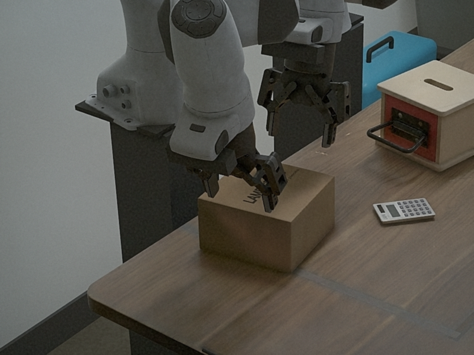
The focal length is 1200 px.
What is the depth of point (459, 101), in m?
1.964
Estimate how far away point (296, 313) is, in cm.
165.8
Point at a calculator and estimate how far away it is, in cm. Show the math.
Position in the image: (412, 210)
Edges: (377, 214), (430, 207)
Span in pixels = √((430 − 377)² + (214 − 207)²) = 53 px
Actual span ≈ 8.7 cm
Depth = focal length × actual span ÷ span in pixels = 1200 × 8.7 ÷ 53 = 197.0 cm
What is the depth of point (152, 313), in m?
1.668
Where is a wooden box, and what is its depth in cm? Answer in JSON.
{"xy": [459, 84], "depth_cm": 202.3}
